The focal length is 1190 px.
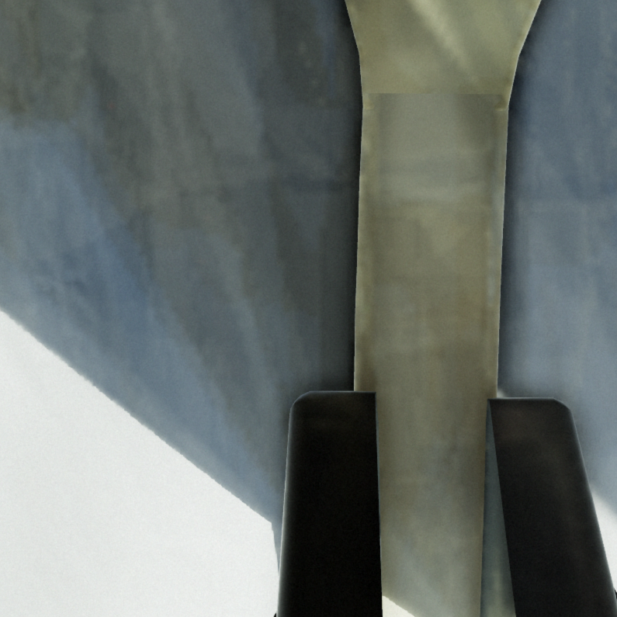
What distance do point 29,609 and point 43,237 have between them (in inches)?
1.39

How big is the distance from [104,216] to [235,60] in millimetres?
18

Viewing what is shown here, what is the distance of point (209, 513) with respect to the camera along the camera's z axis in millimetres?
110

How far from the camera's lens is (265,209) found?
0.349ft

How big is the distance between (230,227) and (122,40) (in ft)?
0.063

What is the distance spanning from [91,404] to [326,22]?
4.1 centimetres

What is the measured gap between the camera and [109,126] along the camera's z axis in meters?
0.108

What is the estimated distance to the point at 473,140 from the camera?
0.303 ft

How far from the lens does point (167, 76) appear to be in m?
0.107

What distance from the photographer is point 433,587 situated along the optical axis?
0.315 feet

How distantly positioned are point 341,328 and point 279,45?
0.026m

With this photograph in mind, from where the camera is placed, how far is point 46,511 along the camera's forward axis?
4.43 inches

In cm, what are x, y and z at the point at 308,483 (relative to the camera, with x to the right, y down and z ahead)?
(0.0, 1.2, 8.3)

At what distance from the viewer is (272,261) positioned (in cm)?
10.7

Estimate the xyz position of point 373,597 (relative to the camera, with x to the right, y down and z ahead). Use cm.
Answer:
(0.4, 1.8, 7.4)

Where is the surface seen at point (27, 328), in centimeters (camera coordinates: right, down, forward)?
(-2.6, 0.2, 11.2)

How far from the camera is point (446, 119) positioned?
0.093 metres

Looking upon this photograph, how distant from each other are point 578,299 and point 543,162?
0.012 metres
